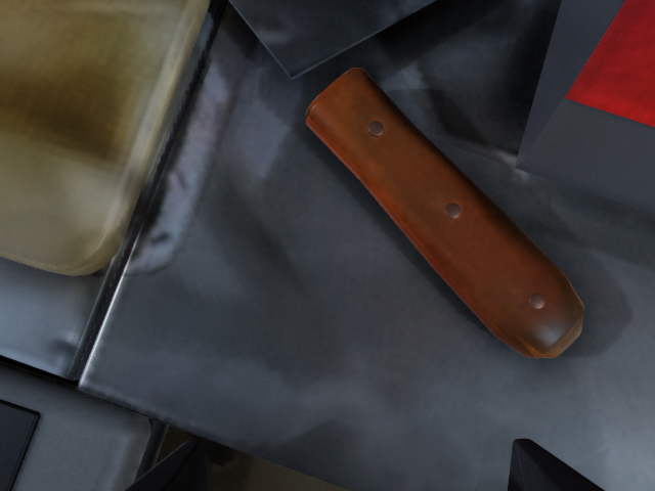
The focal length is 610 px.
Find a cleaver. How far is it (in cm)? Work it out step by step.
Position in the image: (465, 218)
Endpoints: (324, 90), (568, 346)
Size in pixels = √((568 - 324)² + (346 - 90)²) = 354 px
Physical size ≈ 11.9 cm
Distance = focal length · physical size / size in pixels = 610 · 11.9 / 354 = 20.5 cm
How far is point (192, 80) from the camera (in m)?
0.24
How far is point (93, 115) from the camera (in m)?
0.21
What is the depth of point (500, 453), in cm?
21.4
